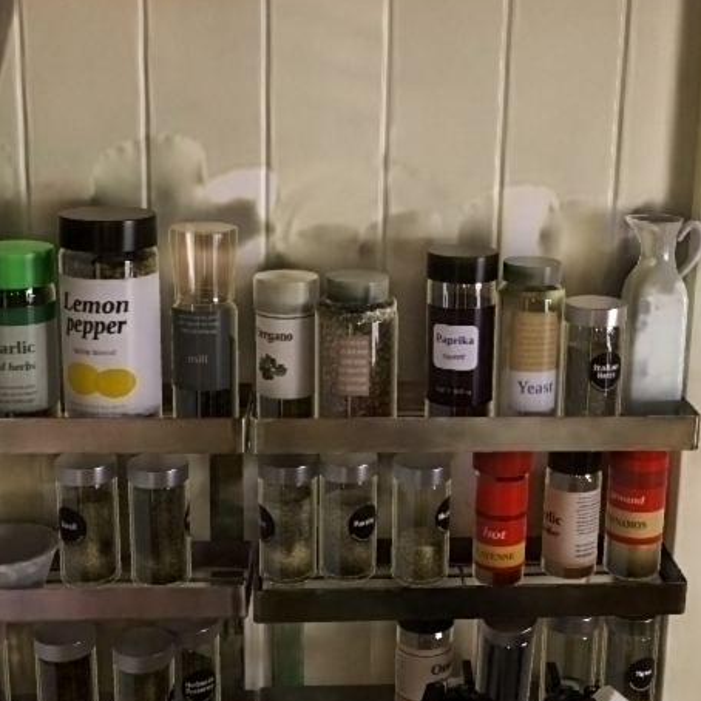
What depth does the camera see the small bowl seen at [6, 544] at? 92.7 cm
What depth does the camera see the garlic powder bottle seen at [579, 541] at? 90.1 cm
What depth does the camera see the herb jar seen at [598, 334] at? 82.1 cm
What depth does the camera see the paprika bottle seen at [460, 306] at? 83.2 cm
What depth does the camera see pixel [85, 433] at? 83.4 cm
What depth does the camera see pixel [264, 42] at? 85.6 cm
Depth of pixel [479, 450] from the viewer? 83.9 cm
